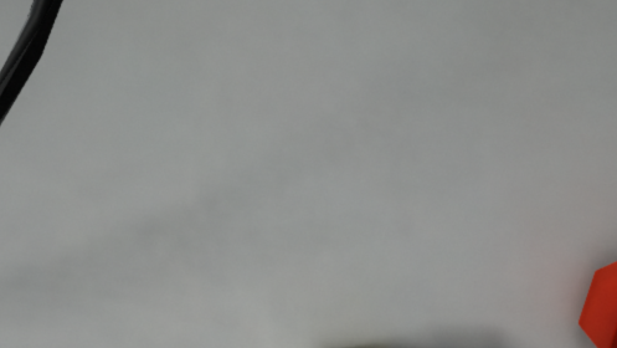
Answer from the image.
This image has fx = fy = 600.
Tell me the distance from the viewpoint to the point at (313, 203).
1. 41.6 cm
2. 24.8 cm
2
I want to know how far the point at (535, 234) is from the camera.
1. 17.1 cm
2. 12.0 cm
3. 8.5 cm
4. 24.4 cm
4
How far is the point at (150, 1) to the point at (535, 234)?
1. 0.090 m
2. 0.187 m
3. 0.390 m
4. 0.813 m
2
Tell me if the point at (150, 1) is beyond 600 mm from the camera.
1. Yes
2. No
2
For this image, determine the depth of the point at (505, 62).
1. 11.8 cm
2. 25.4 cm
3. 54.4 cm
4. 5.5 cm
2
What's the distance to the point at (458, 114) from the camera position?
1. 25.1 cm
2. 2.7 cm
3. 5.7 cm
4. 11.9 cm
1
